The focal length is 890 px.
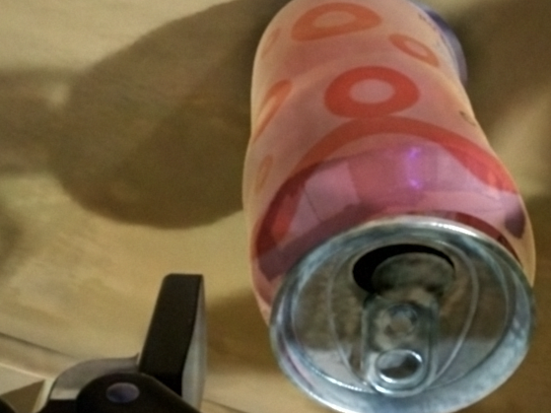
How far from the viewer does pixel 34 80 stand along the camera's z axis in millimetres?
284

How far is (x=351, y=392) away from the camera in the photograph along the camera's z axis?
20.0cm

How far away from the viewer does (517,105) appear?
28.7cm

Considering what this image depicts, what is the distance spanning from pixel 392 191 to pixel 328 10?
81 mm

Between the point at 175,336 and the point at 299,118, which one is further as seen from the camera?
the point at 299,118

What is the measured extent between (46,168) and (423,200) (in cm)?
16.8

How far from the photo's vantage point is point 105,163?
301mm

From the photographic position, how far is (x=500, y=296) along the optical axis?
0.599ft

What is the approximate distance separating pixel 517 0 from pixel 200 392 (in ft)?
0.558

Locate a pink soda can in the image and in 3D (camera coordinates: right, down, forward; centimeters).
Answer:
(416, 265), at (2.8, 1.2, 17.7)

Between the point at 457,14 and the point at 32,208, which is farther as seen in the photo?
the point at 32,208

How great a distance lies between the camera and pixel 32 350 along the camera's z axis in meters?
0.344

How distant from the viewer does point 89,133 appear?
0.966ft

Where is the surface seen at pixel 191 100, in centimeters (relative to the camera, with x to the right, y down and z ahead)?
(-2.7, -3.4, 28.7)

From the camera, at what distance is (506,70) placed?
0.919 ft

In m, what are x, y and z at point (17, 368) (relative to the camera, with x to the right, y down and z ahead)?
(-0.097, 0.061, 0.334)

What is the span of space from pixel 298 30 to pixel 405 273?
83 mm

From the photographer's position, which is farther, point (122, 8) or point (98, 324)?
point (98, 324)
